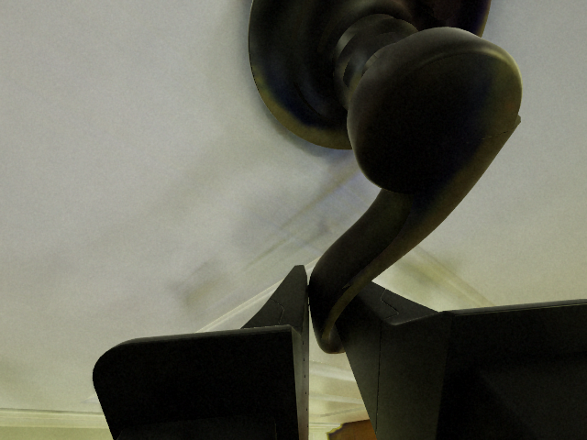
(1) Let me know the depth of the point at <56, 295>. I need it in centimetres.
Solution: Approx. 18.0 cm
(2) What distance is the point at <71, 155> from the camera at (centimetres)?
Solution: Approx. 10.2 cm
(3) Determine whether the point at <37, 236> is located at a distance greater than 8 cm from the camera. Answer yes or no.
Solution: Yes
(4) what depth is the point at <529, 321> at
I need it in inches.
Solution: Approx. 1.6 in
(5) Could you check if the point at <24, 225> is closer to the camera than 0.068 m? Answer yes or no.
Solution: No
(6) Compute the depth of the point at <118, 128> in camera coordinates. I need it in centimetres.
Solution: Approx. 9.5 cm
